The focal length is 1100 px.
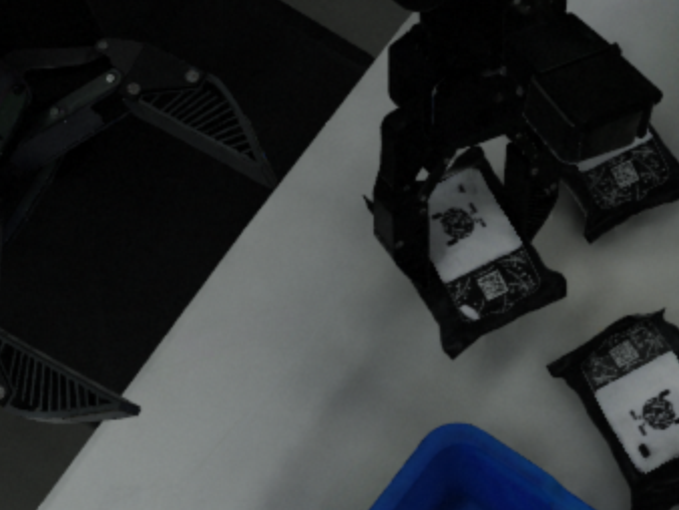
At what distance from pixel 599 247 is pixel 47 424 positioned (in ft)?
3.234

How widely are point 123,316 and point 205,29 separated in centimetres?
38.2

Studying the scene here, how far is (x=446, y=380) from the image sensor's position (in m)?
0.734

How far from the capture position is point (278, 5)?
1412 millimetres

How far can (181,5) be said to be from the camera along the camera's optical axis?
4.628 ft

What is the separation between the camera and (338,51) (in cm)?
138.0

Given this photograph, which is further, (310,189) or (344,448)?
(310,189)

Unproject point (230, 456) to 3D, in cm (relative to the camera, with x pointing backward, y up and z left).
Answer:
(-72.6, -13.4, 7.2)

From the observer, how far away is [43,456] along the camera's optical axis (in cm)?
150.3

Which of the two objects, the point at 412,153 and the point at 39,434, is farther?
the point at 39,434

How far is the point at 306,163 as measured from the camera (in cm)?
79.5

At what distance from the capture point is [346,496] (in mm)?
712

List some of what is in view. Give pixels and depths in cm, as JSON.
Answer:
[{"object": "black packet", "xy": [623, 376], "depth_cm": 68.8}]

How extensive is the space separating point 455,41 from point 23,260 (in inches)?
34.01

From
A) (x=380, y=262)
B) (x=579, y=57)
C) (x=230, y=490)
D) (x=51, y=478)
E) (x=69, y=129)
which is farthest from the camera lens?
(x=51, y=478)

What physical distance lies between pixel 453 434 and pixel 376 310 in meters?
0.137

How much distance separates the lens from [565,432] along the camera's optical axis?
0.718 meters

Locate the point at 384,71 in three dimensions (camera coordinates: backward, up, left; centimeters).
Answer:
(-81.7, 13.5, -3.3)
